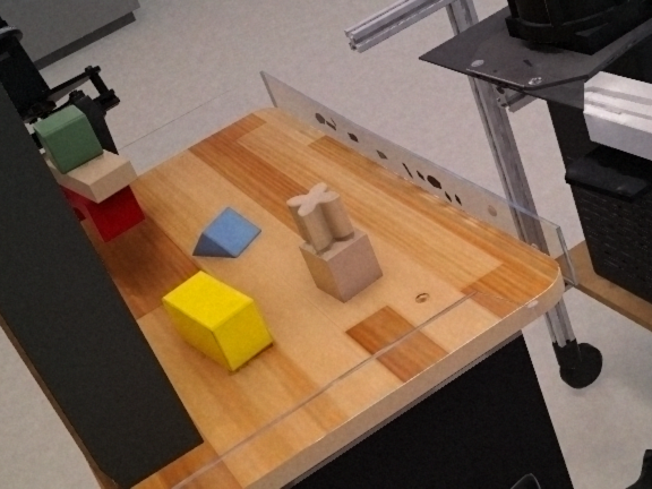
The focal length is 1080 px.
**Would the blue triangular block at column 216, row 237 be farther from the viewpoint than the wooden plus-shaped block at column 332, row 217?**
yes

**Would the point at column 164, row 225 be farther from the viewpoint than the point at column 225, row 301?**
yes

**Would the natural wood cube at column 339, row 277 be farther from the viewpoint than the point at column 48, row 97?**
no

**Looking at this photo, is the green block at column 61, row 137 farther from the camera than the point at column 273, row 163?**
no

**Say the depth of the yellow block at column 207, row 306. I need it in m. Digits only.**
0.585

